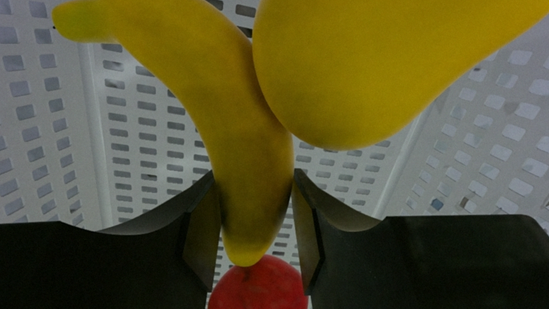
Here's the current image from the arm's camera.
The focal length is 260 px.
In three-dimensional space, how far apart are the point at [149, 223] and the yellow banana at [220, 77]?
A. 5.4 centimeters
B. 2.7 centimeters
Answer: A
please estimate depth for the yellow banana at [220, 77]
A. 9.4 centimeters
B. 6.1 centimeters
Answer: A
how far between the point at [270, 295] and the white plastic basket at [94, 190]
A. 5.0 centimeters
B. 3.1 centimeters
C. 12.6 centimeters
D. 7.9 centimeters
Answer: C
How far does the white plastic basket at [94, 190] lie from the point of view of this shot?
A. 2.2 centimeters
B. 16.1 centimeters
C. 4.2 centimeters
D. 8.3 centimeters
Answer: B
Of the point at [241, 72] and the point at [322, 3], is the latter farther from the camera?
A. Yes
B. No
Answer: B
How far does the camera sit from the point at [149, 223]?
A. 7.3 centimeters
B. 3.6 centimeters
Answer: A
